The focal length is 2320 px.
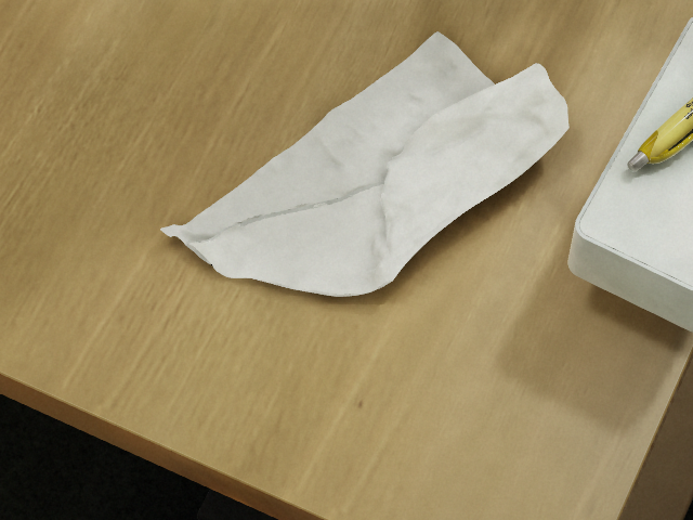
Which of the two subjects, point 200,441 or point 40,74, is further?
point 40,74

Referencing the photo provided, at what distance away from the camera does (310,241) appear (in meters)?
1.178

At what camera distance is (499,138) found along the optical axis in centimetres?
117.5

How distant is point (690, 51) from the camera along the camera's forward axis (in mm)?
1135

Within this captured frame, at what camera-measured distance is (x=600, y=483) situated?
1126 millimetres

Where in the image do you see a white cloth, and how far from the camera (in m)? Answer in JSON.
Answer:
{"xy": [400, 155], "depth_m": 1.201}

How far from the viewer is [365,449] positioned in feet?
3.722

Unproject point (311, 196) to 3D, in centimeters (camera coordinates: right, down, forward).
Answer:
(-1.8, -3.3, 119.2)

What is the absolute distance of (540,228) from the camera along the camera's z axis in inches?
46.68

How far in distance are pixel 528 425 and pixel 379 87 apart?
0.666 ft

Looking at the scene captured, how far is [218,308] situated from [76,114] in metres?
0.135

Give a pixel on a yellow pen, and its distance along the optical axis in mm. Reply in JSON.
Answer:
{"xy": [664, 141], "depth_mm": 1101}

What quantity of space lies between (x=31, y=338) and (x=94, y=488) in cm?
77.3

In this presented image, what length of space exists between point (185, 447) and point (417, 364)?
12.2cm

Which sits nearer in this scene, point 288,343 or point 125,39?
point 288,343

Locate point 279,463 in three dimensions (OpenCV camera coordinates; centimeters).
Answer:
(-3.2, 9.9, 113.1)

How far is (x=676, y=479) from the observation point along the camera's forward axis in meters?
1.576

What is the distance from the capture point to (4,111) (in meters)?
1.216

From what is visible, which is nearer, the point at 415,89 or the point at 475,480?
the point at 475,480
